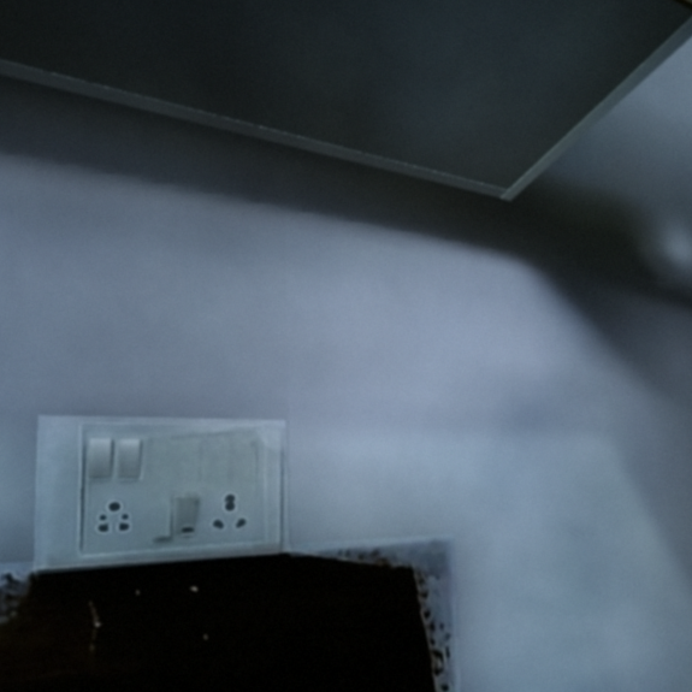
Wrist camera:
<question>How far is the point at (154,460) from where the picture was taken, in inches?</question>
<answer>about 19.4 in</answer>
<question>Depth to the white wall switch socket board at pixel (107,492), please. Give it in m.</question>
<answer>about 0.471 m</answer>
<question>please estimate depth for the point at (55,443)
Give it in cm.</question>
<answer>about 48.0 cm</answer>
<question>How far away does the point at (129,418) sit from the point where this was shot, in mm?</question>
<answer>about 507 mm</answer>
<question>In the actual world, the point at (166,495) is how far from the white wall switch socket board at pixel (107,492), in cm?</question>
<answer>about 5.4 cm</answer>
